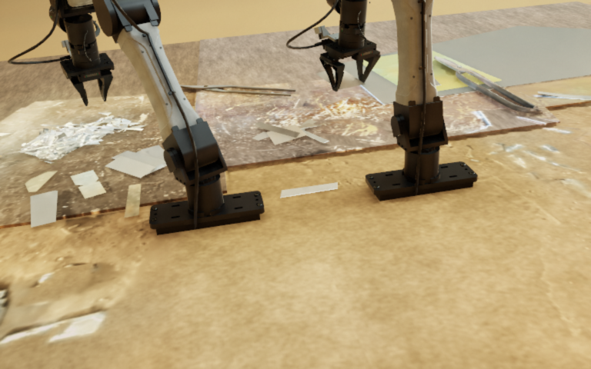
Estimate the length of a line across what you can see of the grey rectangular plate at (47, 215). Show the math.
True size ~ 5.0 cm
Edges: (30, 209), (56, 208)
Apparent size = sqrt((56 - 30)**2 + (209 - 208)**2) = 26 px
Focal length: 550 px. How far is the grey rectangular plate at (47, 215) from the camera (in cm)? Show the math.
Depth = focal length * true size / apparent size = 550 * 5.0 / 26 = 105.8 cm
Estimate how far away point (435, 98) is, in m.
0.971
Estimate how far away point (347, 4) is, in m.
1.167
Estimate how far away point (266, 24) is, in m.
2.433
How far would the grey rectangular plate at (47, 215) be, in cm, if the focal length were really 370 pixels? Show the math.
Depth = focal length * true size / apparent size = 370 * 5.0 / 26 = 71.2 cm
